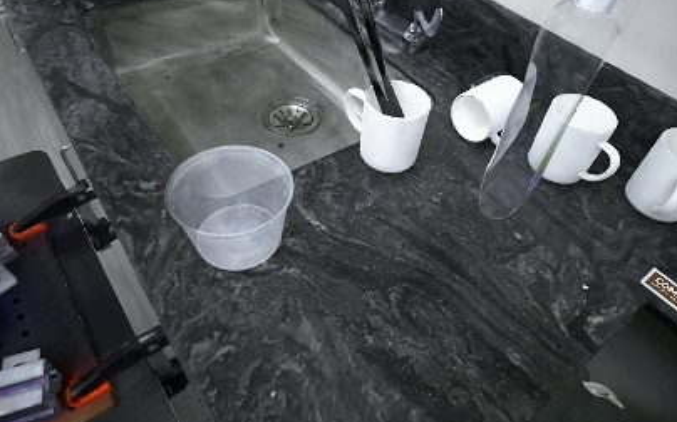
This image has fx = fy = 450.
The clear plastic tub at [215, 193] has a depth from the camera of 0.496 metres.
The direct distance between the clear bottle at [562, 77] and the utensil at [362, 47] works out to 0.220 metres.
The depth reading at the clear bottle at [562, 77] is 0.384 metres.
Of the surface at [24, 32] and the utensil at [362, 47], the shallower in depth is the utensil at [362, 47].
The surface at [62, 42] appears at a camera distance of 0.714 metres.
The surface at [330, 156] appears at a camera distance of 0.579 metres.
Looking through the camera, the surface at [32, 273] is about 0.572 metres away.
